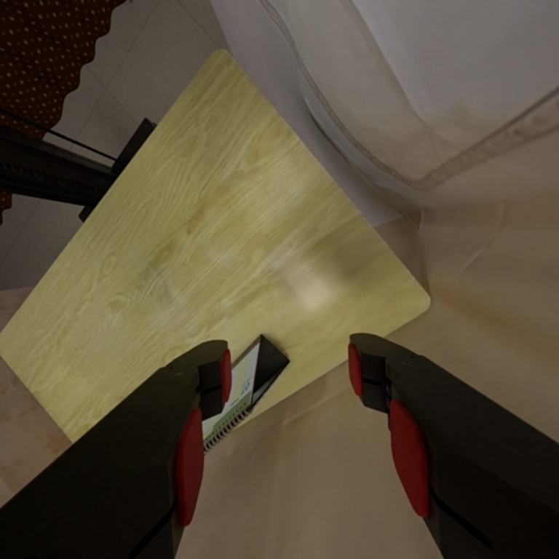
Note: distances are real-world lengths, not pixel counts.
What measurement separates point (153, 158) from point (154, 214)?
111 millimetres

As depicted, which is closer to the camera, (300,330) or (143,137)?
(300,330)

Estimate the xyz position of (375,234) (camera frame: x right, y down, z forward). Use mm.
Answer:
(170, -81, 355)

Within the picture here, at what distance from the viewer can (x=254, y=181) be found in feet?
1.246

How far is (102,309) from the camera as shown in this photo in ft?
1.627

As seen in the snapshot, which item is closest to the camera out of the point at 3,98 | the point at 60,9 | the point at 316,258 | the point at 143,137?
the point at 316,258

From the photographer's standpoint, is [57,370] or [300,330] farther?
[57,370]

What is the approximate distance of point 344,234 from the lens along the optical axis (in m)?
0.365

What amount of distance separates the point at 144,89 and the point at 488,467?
176.7 centimetres

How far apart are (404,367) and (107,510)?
13.0 centimetres

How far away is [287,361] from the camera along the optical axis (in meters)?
0.423

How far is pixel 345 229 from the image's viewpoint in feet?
1.192

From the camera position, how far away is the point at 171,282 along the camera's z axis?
0.447 metres

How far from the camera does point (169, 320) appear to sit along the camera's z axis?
0.464m

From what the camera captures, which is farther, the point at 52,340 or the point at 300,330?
the point at 52,340

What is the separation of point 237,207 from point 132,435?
378 millimetres

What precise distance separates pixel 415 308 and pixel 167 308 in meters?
0.512

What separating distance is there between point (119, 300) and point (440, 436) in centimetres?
60.5

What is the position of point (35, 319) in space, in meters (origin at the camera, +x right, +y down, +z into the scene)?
(-0.664, 0.110, 0.544)

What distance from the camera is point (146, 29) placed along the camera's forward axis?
1083 millimetres

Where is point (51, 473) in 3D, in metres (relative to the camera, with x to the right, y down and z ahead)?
(-0.068, 0.058, 0.060)

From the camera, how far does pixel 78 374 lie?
54.6 centimetres

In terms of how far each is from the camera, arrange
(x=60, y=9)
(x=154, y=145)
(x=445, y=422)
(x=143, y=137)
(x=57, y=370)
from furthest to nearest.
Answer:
(x=60, y=9) > (x=143, y=137) > (x=57, y=370) > (x=154, y=145) > (x=445, y=422)
